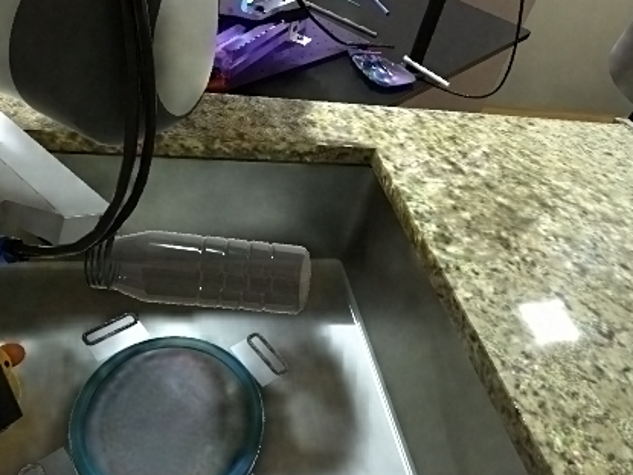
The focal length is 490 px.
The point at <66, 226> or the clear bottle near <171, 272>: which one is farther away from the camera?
clear bottle near <171, 272>
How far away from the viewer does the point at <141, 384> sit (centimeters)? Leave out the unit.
40
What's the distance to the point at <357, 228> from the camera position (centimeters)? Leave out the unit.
53
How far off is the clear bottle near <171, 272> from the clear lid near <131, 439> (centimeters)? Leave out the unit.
14
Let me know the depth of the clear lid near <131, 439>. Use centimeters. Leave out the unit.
37
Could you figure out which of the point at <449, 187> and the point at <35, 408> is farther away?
point at <449, 187>
